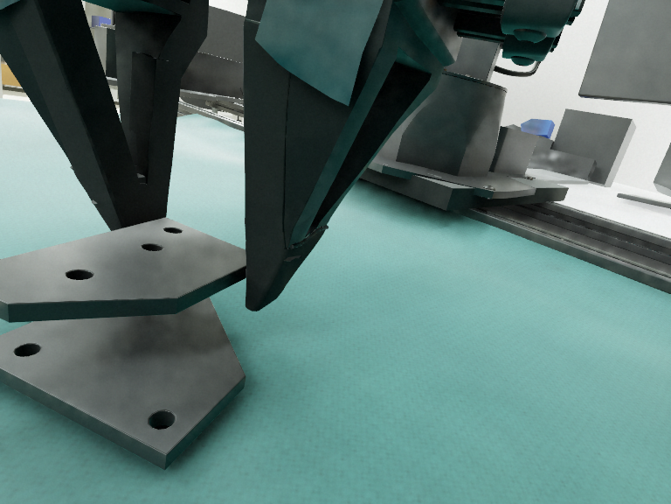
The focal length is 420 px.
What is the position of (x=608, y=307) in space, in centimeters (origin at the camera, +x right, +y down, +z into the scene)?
(14.1, 2.9, 22.0)

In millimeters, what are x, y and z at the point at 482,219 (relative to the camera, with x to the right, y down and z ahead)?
(107, -24, 307)

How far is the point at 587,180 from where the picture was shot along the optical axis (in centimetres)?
111.2

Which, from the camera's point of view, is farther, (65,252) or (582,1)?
(65,252)

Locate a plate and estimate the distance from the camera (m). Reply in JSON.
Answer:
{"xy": [98, 280], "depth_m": 0.089}

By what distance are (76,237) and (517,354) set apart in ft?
0.573

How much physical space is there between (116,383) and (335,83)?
7.6cm

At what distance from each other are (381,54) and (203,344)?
8.2 cm

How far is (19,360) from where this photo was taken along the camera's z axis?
9.2 cm

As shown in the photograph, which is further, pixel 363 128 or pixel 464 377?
pixel 464 377

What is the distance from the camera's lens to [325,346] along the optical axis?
0.438 ft

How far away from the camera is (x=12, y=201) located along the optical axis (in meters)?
0.187

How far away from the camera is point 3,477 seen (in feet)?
0.242

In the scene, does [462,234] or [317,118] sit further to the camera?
[462,234]

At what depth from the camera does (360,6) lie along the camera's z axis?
0.207 ft

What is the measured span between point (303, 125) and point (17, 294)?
6.1 cm

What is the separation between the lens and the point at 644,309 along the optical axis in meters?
0.223

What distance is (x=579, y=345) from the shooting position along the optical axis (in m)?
0.174
